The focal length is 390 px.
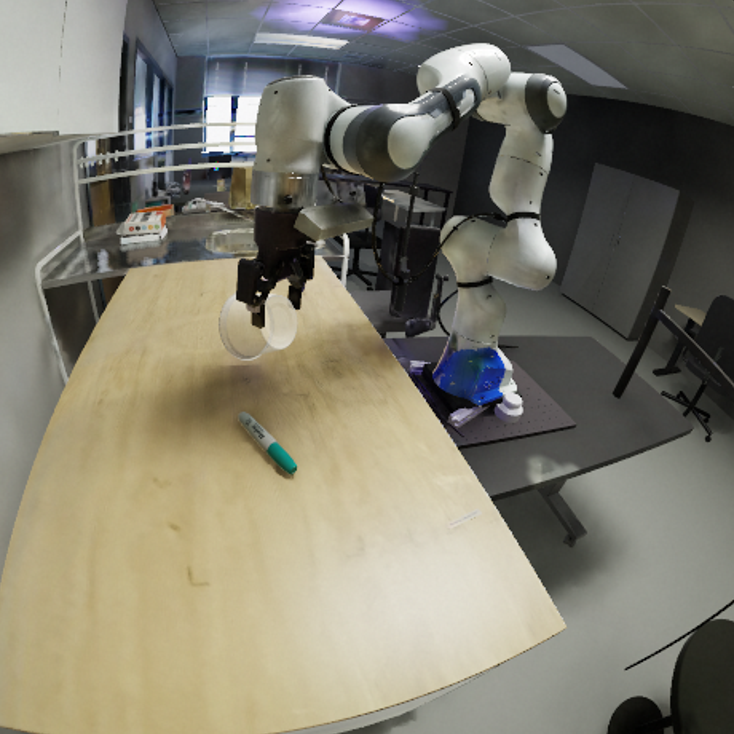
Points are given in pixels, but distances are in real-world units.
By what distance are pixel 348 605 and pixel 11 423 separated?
107.6 centimetres

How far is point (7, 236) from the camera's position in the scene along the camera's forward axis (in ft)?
2.43

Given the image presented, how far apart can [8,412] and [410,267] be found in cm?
164.7

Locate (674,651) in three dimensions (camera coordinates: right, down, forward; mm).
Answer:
(1362, 1164, 945)

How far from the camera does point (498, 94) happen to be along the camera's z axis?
1.820 feet

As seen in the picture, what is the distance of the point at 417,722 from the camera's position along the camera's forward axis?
806 millimetres

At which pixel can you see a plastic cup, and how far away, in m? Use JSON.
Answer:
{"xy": [267, 340], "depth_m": 0.550}

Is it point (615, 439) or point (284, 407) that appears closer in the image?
point (284, 407)

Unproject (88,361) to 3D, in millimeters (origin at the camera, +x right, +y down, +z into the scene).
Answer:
(-554, -23, 629)

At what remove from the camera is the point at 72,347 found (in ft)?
4.26

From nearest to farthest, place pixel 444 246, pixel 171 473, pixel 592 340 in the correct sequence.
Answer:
pixel 171 473, pixel 444 246, pixel 592 340

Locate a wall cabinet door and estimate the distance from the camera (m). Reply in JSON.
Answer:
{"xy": [35, 101], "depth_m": 0.400}

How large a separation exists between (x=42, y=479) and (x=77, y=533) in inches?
4.94

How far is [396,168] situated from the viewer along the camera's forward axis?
1.353 feet

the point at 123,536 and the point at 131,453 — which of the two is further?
the point at 131,453

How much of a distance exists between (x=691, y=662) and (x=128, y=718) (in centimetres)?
126.4

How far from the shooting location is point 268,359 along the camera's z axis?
70.3cm

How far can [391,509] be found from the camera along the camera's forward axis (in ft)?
1.50

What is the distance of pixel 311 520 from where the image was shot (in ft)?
1.40
